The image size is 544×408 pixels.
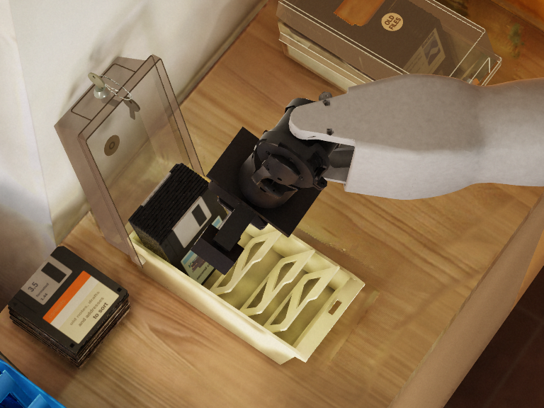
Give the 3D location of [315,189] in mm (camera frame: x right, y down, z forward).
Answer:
(44, -15, 1702)

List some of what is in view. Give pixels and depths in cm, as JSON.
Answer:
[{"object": "yellow plastic disk rack", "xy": [289, 314], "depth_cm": 186.1}, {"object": "black floppy disk", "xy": [177, 169], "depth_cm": 189.4}]

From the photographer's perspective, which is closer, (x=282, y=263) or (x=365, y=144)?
(x=365, y=144)

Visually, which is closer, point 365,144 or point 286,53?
point 365,144

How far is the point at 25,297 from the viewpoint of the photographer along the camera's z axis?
187.0cm

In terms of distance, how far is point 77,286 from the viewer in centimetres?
187.8

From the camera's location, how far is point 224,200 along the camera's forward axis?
5.575 feet

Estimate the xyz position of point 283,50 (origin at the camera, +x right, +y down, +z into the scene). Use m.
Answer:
(0.014, -0.187, 2.067)

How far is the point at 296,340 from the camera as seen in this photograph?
74.87 inches

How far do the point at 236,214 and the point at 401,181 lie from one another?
0.176m

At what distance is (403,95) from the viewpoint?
5.107 feet

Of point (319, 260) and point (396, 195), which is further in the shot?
point (319, 260)

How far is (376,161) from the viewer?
5.064ft

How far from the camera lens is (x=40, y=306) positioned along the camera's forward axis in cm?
186.6

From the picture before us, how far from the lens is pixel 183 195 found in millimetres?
1880

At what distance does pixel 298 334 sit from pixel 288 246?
3.92 inches

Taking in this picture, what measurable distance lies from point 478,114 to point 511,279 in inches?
37.30

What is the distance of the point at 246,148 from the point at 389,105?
198 mm
